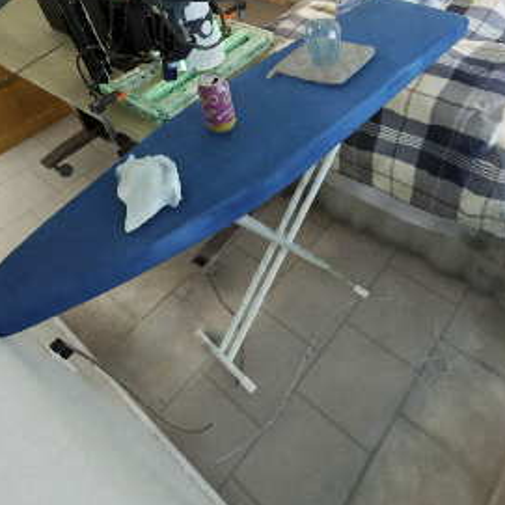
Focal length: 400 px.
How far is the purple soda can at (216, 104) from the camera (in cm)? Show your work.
Actual size ≈ 12.3 cm
Edges: (209, 72), (222, 131)
Apparent size = √((222 - 209)² + (131 - 72)²) = 60 px
Depth = focal length × actual size / apparent size = 400 × 12.3 / 60 = 82.0 cm
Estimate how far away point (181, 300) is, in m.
1.611
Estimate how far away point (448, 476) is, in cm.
118.6
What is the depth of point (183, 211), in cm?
72.5
